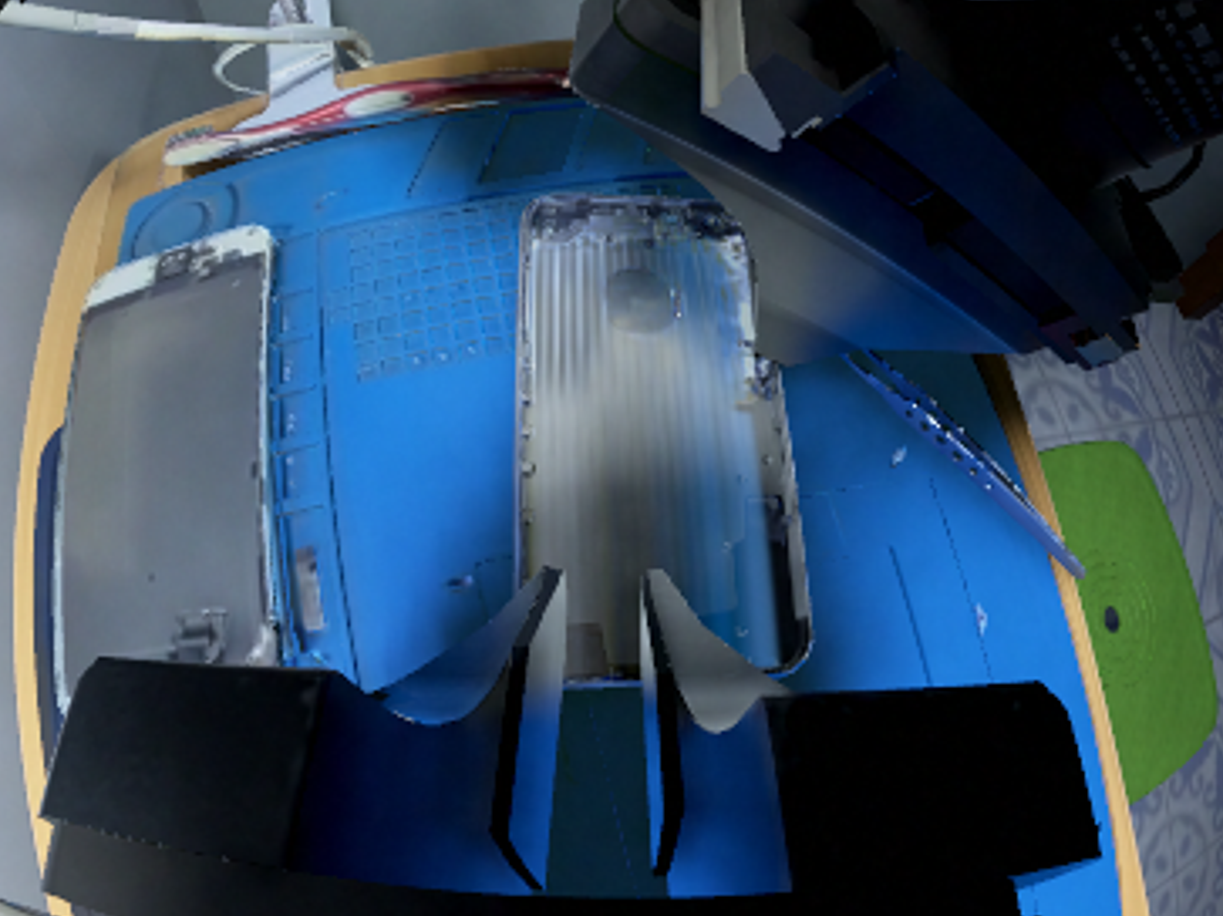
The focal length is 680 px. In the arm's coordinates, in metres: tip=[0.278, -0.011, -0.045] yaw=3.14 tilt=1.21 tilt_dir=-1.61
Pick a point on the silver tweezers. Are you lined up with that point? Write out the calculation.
Silver tweezers: at (1015, 510)
Going straight down, the gripper lands at: (591, 594)
Offset right in the image ≈ 0.134 m
Offset up in the image ≈ 0.028 m
Image right, in the arm's axes = (cos(yaw), sin(yaw)) = (cos(3.14), sin(3.14)) = (-1.000, 0.002)
Image up, in the arm's axes = (-sin(yaw), cos(yaw)) = (-0.002, -1.000)
Move = offset right × image right + offset up × image up = 0.134 × (-1.000, 0.002) + 0.028 × (-0.002, -1.000) = (-0.134, -0.028) m
New position = tip + move = (0.278, -0.011) + (-0.134, -0.028) = (0.144, -0.039) m
Length of the move = √((-0.134)² + (-0.028)²) = 0.137 m
Lined up (within 0.02 m)? 0.137 ≥ 0.02, so no
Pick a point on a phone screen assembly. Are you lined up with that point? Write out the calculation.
Phone screen assembly: at (193, 520)
Going straight down, the gripper lands at: (591, 594)
Offset right in the image ≈ -0.108 m
Offset up in the image ≈ 0.014 m
Image right, in the arm's axes = (cos(yaw), sin(yaw)) = (cos(3.14), sin(3.14)) = (-1.000, 0.002)
Image up, in the arm's axes = (-sin(yaw), cos(yaw)) = (-0.002, -1.000)
Move = offset right × image right + offset up × image up = -0.108 × (-1.000, 0.002) + 0.014 × (-0.002, -1.000) = (0.108, -0.014) m
New position = tip + move = (0.278, -0.011) + (0.108, -0.014) = (0.386, -0.025) m
Length of the move = √(0.108² + (-0.014)²) = 0.109 m
Lined up (within 0.02 m)? 0.109 ≥ 0.02, so no
